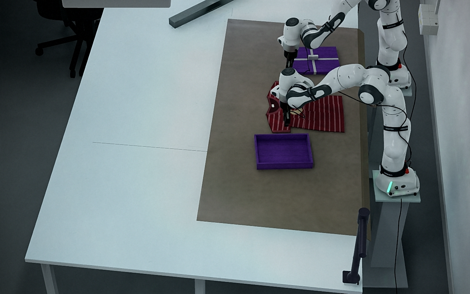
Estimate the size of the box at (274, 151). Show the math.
Physical size ≈ 28.8 cm
Opposite edges: (255, 152), (311, 150)
Size in the image = sqrt((311 - 255)^2 + (152 - 150)^2) = 56 px
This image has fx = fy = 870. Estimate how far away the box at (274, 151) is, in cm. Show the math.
Distance from the camera = focal length * physical size / size in the image = 870 * 28.8 / 56 = 447.4 cm
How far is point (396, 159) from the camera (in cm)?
430.3
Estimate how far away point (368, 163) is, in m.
4.511
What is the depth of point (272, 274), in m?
3.964
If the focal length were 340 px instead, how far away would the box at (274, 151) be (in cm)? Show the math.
Distance from the camera = focal length * physical size / size in the image = 340 * 28.8 / 56 = 174.9 cm
